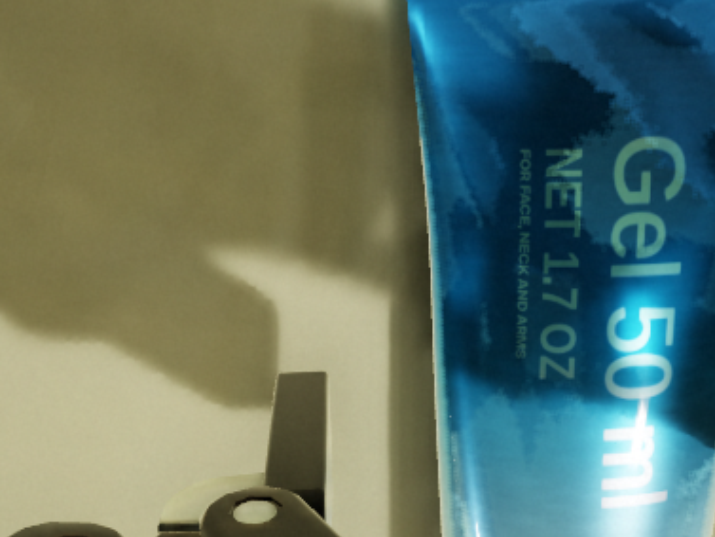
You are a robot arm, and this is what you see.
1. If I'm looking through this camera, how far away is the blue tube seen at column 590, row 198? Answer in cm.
14.9 cm
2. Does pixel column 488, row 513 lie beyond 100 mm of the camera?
yes
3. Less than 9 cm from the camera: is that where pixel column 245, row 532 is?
no
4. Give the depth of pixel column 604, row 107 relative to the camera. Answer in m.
0.147 m
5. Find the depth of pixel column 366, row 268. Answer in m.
0.169 m
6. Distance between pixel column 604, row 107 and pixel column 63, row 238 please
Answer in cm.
8.0 cm
